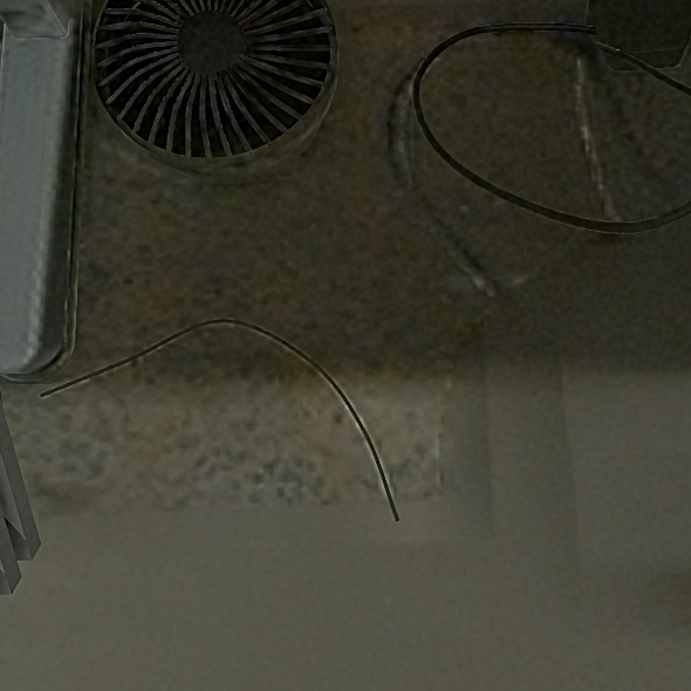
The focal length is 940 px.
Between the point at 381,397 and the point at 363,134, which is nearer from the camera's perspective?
the point at 381,397

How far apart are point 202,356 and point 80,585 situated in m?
0.207

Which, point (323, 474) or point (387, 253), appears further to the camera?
point (387, 253)

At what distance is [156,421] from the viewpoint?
79.2cm

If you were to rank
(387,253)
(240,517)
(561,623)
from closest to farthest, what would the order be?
1. (561,623)
2. (240,517)
3. (387,253)

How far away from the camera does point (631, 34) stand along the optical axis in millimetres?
844

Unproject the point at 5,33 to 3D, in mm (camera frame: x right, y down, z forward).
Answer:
(-305, -281, 903)

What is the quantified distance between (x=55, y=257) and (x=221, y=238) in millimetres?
137

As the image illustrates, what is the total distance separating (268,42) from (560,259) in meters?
0.317

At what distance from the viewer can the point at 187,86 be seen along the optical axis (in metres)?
0.803

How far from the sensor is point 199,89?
834mm

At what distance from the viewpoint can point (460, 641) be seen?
0.706 metres

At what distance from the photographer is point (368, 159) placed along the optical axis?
2.817 ft

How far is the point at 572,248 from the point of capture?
810 millimetres

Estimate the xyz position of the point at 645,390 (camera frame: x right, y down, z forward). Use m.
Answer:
(0.250, 0.037, 0.760)

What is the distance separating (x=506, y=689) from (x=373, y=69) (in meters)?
0.564

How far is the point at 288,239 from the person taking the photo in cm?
83.8
